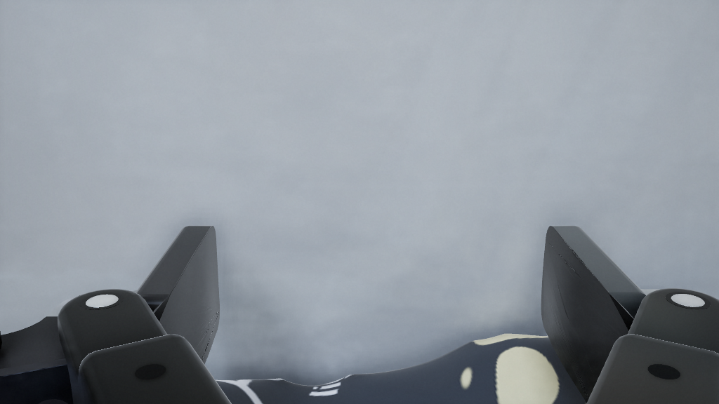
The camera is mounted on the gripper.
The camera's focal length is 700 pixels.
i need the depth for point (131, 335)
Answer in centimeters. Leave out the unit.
8.7
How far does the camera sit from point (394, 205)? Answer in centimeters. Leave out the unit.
15.6
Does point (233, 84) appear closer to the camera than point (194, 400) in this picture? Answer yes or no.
No
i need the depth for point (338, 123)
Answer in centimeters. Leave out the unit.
14.2
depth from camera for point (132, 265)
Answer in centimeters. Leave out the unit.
15.8
